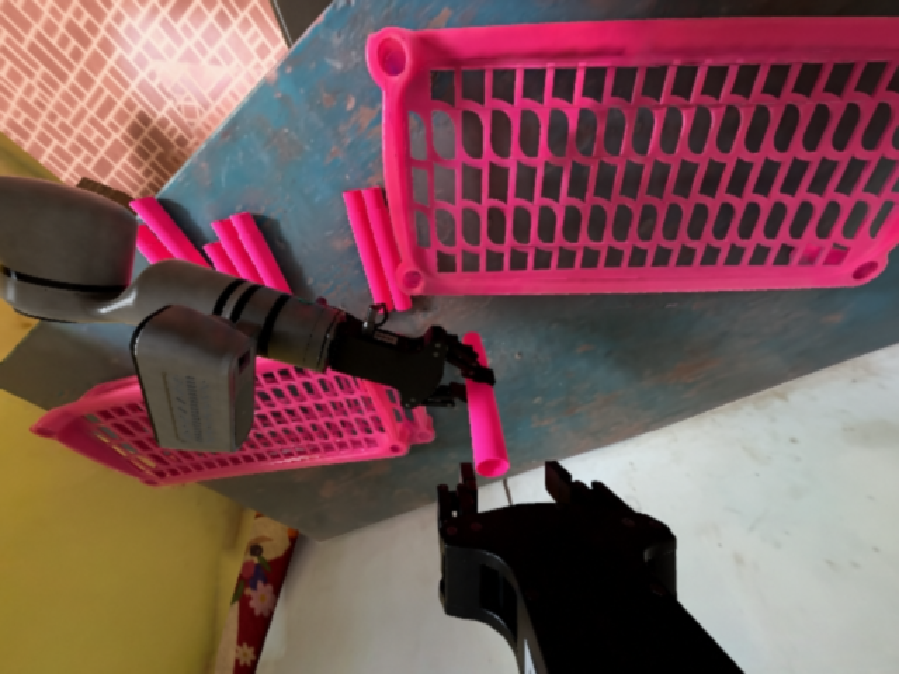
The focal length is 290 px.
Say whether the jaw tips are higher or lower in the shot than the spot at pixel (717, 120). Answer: lower
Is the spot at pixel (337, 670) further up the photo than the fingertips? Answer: no
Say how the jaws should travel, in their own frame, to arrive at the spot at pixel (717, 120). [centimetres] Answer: 24.2 centimetres right, 31.1 centimetres up, 10.4 centimetres forward
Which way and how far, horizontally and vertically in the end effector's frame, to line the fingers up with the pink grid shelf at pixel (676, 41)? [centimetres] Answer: 17.6 centimetres right, 36.1 centimetres up
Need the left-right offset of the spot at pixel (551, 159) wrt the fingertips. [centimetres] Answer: 7.8 centimetres right
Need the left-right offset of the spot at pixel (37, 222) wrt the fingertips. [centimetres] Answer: 28.8 centimetres left
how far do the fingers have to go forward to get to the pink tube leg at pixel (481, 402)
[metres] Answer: 0.077 metres
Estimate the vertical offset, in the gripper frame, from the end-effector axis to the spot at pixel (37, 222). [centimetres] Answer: 15.6 centimetres up
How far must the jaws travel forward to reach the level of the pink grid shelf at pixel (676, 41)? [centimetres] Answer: 7.7 centimetres
